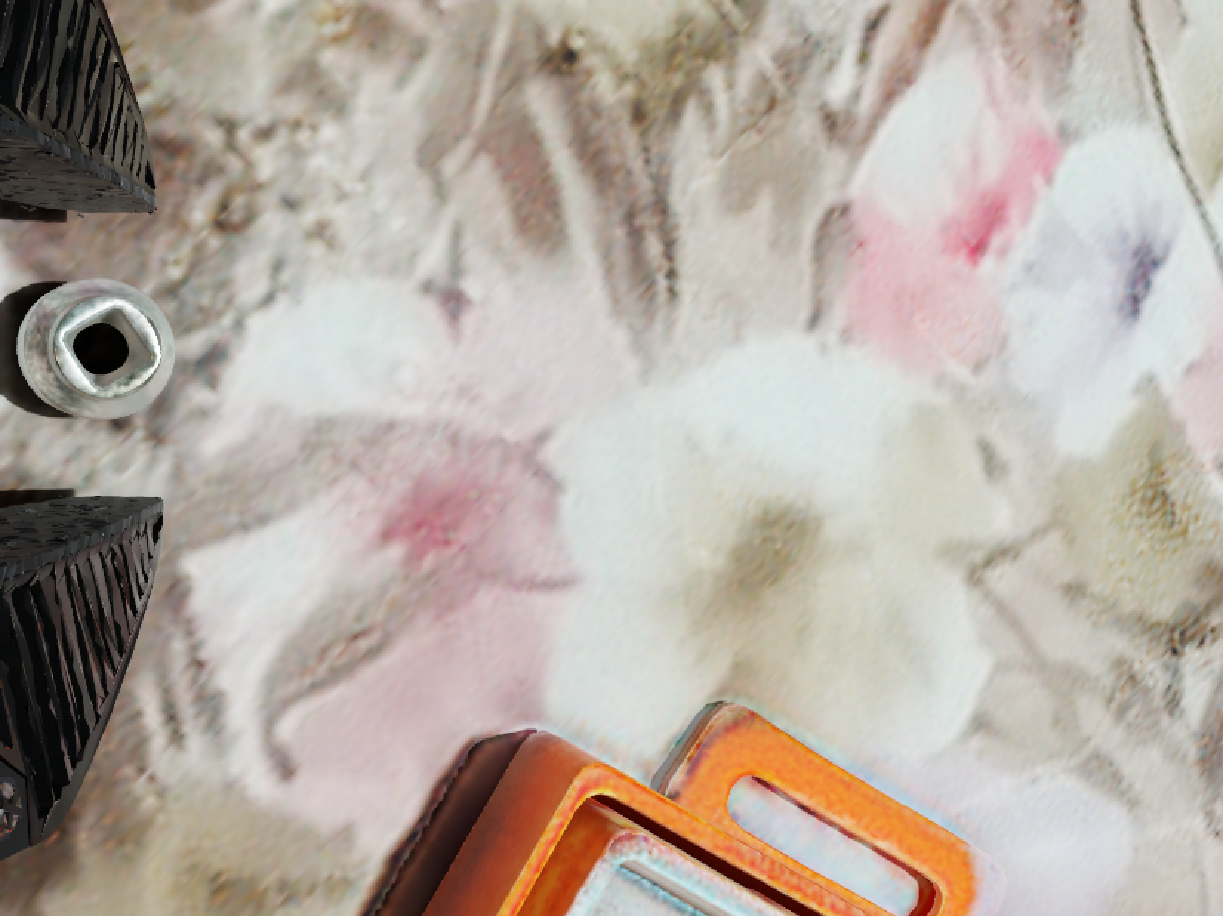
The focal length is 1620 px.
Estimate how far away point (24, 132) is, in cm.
14.5
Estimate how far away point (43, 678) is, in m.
0.150
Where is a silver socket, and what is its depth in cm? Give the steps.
Location: (70, 379)
Edge pixels: (79, 417), (113, 279)
Apparent span = sqrt((113 - 79)^2 + (417 - 279)^2) = 142 px
Real span ≈ 1.7 cm
Depth = focal length * real span / apparent span = 1620 * 1.7 / 142 = 19.4 cm
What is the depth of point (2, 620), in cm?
14.4
